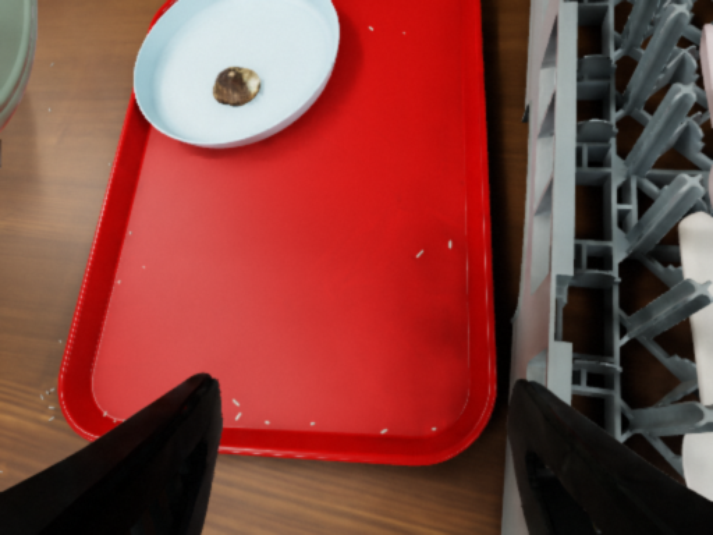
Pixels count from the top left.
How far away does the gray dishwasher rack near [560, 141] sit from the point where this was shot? The camera is 23.2 cm from the gray dishwasher rack near [560, 141].
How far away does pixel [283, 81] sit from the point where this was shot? The camera is 40.6 cm from pixel [283, 81].
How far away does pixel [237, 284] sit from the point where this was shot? The camera is 35.1 cm from pixel [237, 284].
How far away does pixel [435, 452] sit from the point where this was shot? The camera is 27.2 cm from pixel [435, 452].
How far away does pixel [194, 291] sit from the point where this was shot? The camera is 35.6 cm from pixel [194, 291].
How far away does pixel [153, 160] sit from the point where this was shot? The camera is 40.8 cm from pixel [153, 160].
